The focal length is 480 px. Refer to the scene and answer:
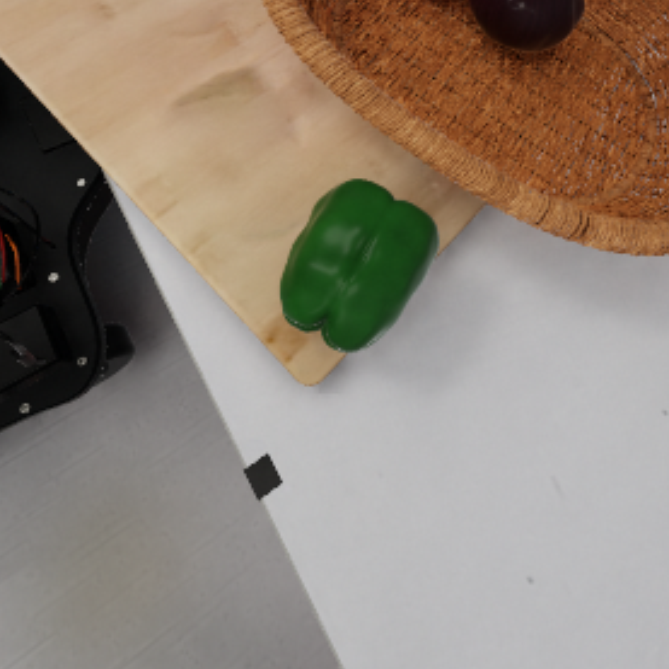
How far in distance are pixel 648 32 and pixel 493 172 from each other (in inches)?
9.23

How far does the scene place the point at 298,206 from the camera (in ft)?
1.028

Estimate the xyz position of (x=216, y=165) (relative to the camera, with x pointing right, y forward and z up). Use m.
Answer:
(-0.076, 0.315, 0.121)

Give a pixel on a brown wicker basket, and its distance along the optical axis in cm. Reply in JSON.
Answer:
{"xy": [317, 35], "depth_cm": 23.1}

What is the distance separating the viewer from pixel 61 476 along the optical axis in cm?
83.0

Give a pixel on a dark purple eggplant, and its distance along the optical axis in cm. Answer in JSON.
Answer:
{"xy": [554, 1], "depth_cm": 24.4}

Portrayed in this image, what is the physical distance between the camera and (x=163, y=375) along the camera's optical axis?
835mm

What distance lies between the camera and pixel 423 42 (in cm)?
31.1

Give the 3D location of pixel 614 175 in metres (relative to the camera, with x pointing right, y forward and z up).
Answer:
(0.214, 0.310, 0.121)

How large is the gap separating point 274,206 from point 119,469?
613mm

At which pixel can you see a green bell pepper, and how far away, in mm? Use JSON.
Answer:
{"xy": [339, 286], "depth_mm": 238}

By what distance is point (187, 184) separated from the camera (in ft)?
1.030

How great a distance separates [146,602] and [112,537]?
90mm

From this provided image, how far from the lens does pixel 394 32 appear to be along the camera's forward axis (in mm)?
312

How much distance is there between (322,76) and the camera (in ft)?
0.772

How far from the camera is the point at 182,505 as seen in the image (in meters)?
0.828
